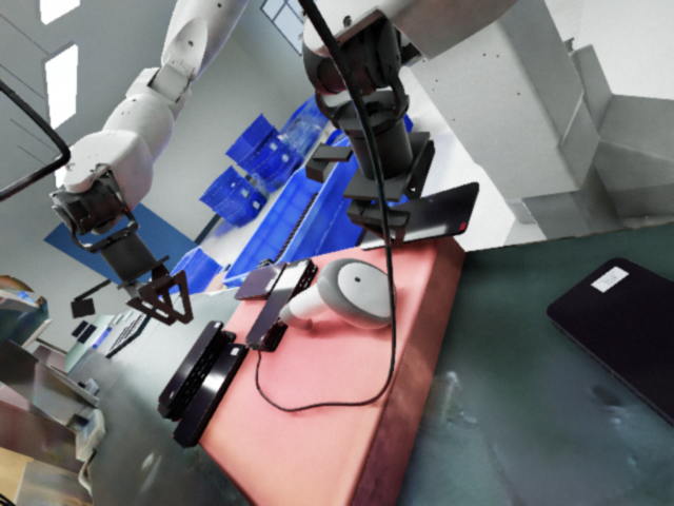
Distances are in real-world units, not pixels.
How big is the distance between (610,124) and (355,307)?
86.4 centimetres

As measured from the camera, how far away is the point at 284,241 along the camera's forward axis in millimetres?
1404

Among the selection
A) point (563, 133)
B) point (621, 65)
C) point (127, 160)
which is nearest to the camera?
point (127, 160)

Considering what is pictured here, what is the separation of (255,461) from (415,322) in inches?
9.65

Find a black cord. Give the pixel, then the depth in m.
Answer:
(313, 8), 0.070 m

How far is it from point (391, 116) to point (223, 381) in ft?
1.52

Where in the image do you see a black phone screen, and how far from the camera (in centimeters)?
[457, 200], 38.9 centimeters

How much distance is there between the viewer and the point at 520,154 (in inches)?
26.96

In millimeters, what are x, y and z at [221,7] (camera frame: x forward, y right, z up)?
(693, -236, 501)

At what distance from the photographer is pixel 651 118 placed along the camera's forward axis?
30.96 inches

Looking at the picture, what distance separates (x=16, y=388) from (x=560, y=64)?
1777mm

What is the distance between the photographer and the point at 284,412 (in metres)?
0.41

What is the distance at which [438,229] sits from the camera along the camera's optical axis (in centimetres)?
38.2

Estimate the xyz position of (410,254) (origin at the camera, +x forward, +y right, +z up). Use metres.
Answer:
(0.432, 0.093, -0.002)

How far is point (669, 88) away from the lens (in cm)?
134.7

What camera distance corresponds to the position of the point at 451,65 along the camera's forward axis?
24.01 inches

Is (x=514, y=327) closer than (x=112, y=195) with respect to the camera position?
Yes

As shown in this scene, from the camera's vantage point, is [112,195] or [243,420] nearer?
[243,420]

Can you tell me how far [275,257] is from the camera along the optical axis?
1361mm
